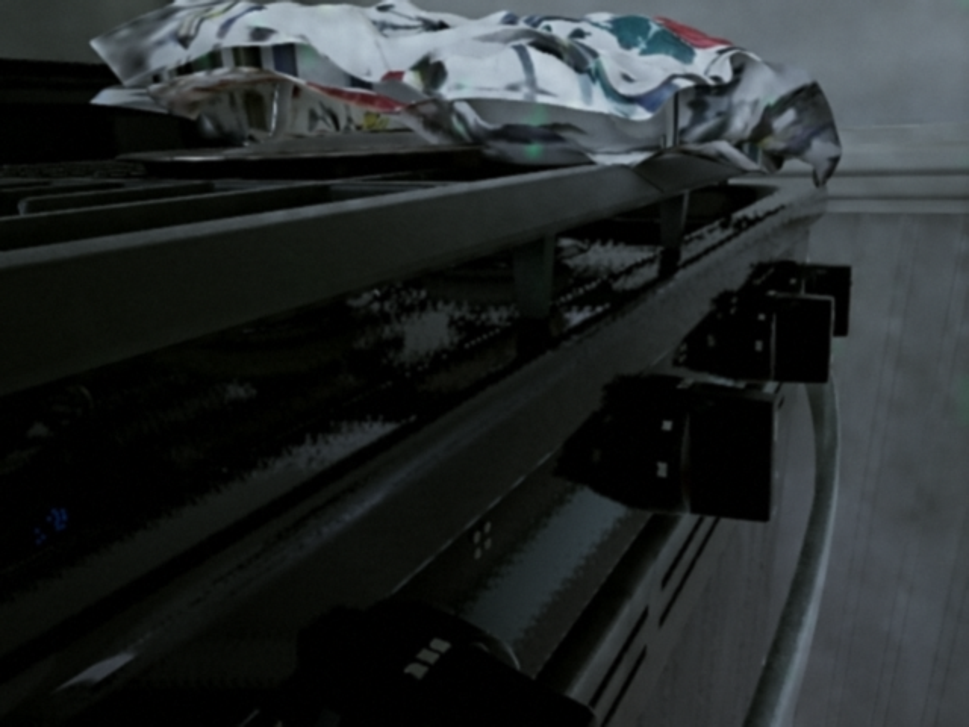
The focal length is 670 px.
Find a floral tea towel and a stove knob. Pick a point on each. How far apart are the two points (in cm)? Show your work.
Floral tea towel: pixel (510, 81), depth ≈ 21.2 cm
Stove knob: pixel (680, 446), depth ≈ 23.0 cm
Gap in the image plane ≈ 13.1 cm
Depth gap = 23.0 - 21.2 = 1.8 cm
Straight-line distance = sqrt(gap in the image plane^2 + depth gap^2) = sqrt(13.1^2 + 1.8^2) = 13.2 cm
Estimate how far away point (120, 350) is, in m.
0.07
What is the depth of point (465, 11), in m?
0.75
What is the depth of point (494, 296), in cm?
33.6
